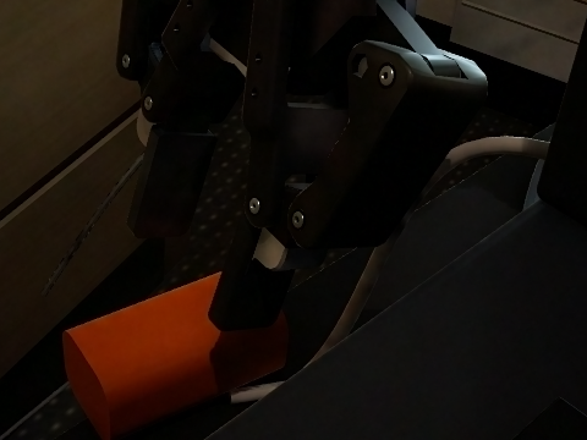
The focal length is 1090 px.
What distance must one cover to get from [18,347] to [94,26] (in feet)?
1.16

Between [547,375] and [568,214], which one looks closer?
[547,375]

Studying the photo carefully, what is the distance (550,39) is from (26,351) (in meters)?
0.84

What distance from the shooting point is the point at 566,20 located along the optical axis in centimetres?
150.2

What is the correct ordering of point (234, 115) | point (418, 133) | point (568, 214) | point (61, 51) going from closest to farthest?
point (568, 214) → point (418, 133) → point (61, 51) → point (234, 115)

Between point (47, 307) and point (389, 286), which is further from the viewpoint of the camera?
point (47, 307)

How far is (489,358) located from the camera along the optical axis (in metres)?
0.20

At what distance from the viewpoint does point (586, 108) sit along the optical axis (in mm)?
220

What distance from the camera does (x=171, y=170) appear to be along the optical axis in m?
0.34

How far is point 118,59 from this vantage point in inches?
13.70

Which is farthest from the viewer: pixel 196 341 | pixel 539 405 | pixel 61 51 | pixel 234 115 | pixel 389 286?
pixel 234 115

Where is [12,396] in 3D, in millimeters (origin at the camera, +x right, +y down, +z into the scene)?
(-307, 194, 1196)

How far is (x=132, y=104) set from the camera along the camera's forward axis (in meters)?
1.17

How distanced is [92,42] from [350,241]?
821mm

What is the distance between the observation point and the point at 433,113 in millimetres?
257

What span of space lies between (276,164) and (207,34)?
59 millimetres

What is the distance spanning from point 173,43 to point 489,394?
0.16m

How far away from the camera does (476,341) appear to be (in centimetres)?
20.7

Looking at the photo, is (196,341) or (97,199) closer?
(196,341)

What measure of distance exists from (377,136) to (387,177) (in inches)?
0.64

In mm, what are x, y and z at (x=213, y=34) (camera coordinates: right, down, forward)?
(-23, -53, 314)

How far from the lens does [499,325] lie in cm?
21.1

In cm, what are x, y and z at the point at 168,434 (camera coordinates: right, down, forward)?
(-4.0, 6.9, 34.9)
